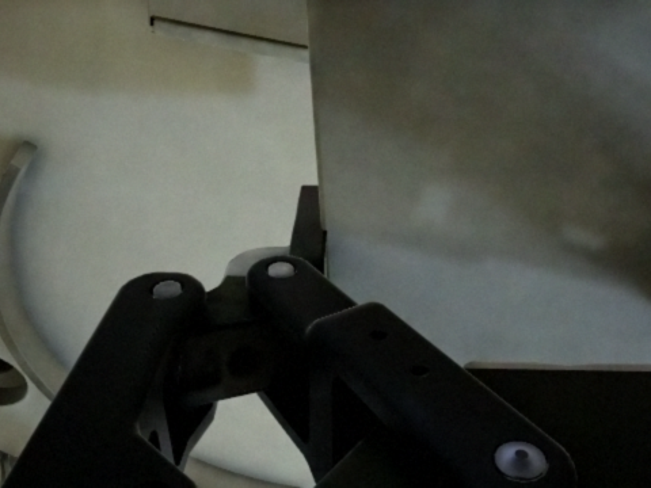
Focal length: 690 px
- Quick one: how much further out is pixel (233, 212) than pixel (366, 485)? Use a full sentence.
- The depth gap between pixel (366, 485) and the farther pixel (233, 212) is 293 mm.
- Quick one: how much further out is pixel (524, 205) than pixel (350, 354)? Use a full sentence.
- The depth gap between pixel (350, 354) and the farther pixel (524, 205) is 38 mm.
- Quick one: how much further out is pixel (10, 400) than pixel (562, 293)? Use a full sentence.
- The depth gap between pixel (562, 293) and the farther pixel (10, 400) is 367 mm.
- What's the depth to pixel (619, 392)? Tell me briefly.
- The photo places pixel (619, 392) at a depth of 93 mm.
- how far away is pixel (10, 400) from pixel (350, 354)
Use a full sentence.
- Measured in 3D, the distance from pixel (350, 354) to pixel (10, 400) is 489 mm.
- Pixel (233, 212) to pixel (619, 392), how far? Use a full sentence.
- Pixel (619, 392) lies at a distance from pixel (233, 212) of about 296 mm.
